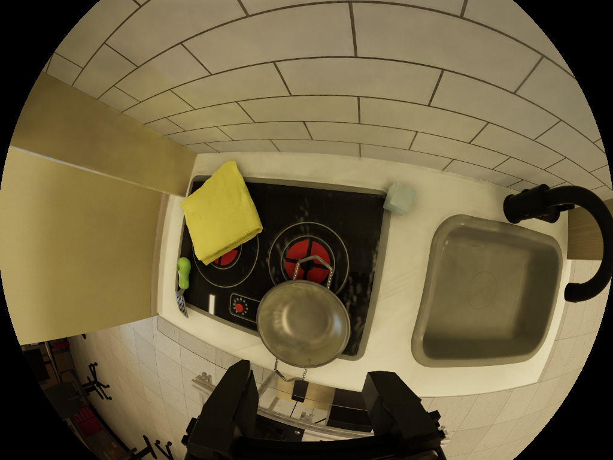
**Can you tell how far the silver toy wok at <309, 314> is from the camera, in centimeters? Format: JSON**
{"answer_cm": 22.3}

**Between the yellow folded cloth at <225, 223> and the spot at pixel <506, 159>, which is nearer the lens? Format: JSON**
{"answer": "spot at pixel <506, 159>"}

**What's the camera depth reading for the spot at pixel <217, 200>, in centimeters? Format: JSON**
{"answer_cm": 25.7}

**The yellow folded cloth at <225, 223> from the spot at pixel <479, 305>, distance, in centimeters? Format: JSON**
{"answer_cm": 37.9}

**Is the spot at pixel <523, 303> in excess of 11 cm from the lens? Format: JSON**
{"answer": true}

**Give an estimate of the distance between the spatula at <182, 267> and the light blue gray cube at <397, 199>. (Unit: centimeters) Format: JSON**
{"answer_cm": 27.2}

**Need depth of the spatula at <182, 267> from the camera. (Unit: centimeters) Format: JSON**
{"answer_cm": 24.9}

